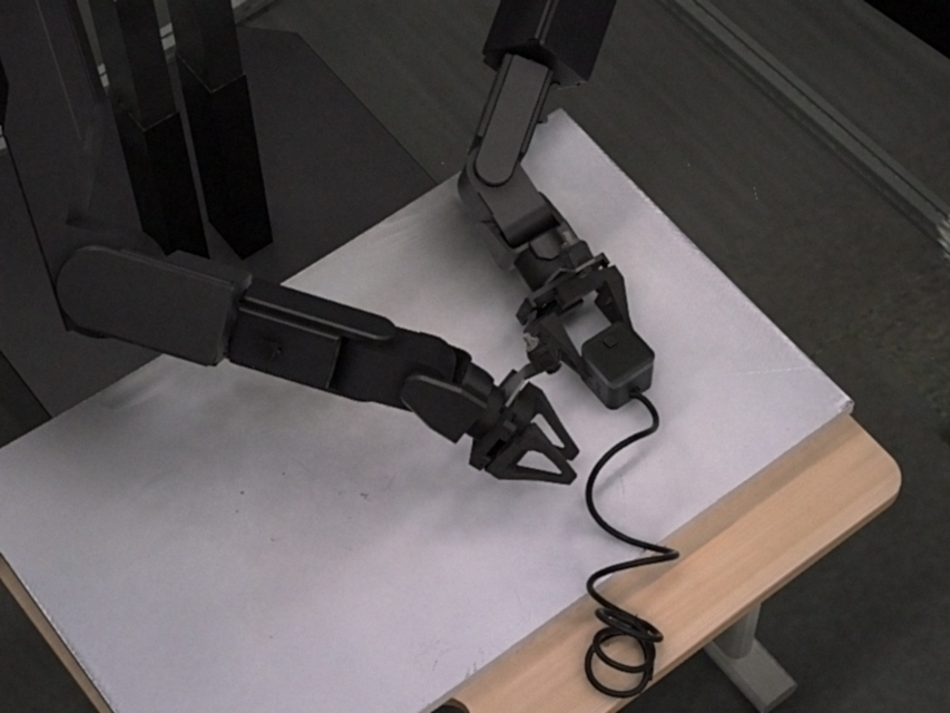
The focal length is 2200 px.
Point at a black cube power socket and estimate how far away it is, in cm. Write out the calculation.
Position in the image: (624, 359)
Edges: (586, 385), (648, 344)
Size in the image = √((648 − 586)² + (385 − 344)²) = 74 px
Physical size ≈ 8.2 cm
Distance = focal length × physical size ÷ size in the image = 2200 × 8.2 ÷ 74 = 243.8 cm
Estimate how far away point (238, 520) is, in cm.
222.7
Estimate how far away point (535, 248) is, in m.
2.292
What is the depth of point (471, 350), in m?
2.341
